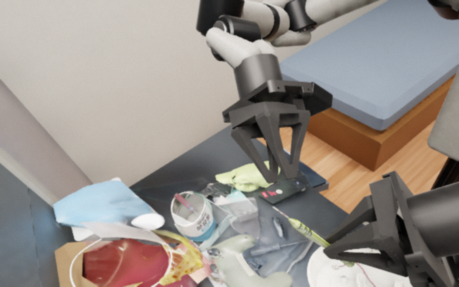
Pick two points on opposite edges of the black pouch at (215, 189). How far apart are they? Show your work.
True span ≈ 8.8 cm
Opposite edges: (203, 189), (231, 189)
Apparent span = 231 − 203 = 28 px
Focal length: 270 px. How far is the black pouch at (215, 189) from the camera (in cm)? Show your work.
Depth = focal length × true span ÷ apparent span = 270 × 8.8 ÷ 28 = 84.9 cm
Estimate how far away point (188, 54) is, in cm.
160.2
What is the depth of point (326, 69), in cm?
177.8
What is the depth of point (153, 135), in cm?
174.6
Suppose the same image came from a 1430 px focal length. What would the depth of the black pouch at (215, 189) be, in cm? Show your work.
Depth = focal length × true span ÷ apparent span = 1430 × 8.8 ÷ 28 = 449.4 cm
